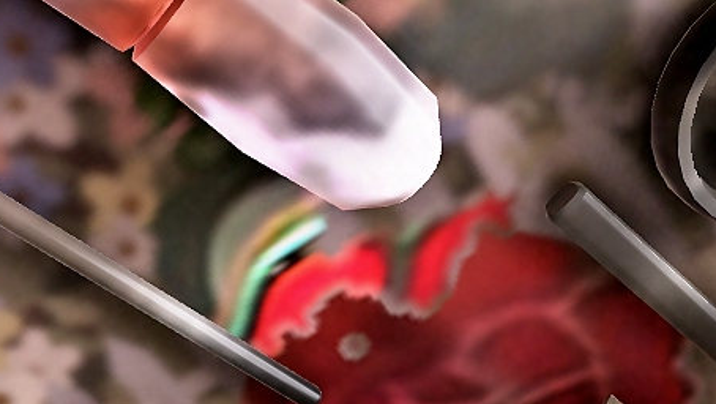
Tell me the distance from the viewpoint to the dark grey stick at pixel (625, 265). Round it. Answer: The dark grey stick at pixel (625, 265) sits about 10 centimetres away.
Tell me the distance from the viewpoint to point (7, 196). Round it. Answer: Point (7, 196) sits about 8 centimetres away.
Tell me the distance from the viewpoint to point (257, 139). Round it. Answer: Point (257, 139) sits about 8 centimetres away.
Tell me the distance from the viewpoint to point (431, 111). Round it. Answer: Point (431, 111) sits about 8 centimetres away.
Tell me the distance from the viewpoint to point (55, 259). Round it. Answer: Point (55, 259) sits about 8 centimetres away.
